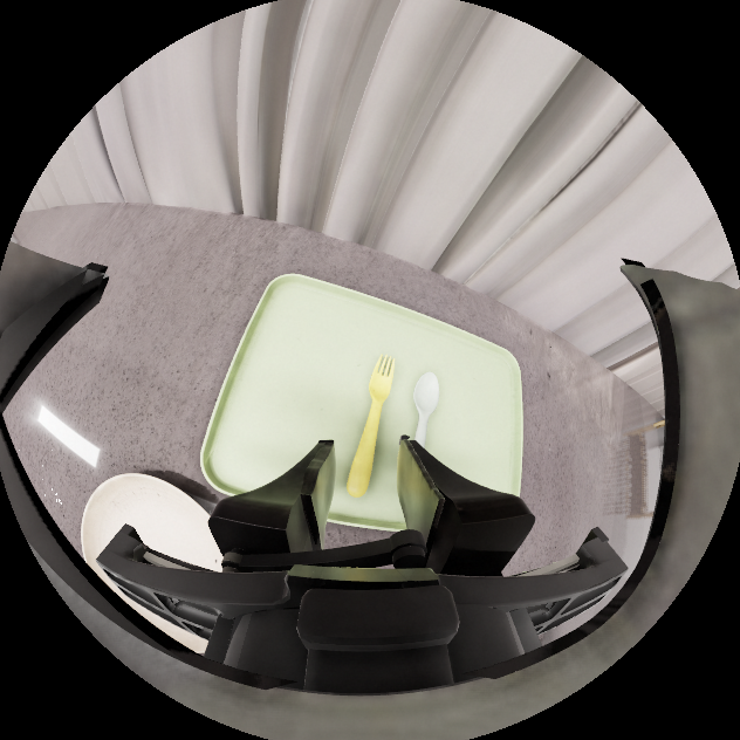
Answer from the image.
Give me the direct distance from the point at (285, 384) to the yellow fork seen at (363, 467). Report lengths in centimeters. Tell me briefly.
The point at (285, 384) and the yellow fork seen at (363, 467) are 11.8 cm apart.
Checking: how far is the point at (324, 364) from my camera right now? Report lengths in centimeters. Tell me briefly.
The point at (324, 364) sits 28.8 cm from the camera.
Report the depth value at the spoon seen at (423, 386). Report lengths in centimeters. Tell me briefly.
In this image, the depth of the spoon seen at (423, 386) is roughly 30.6 cm.
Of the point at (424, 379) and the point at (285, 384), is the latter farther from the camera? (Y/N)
N
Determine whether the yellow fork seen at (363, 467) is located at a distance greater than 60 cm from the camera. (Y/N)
N
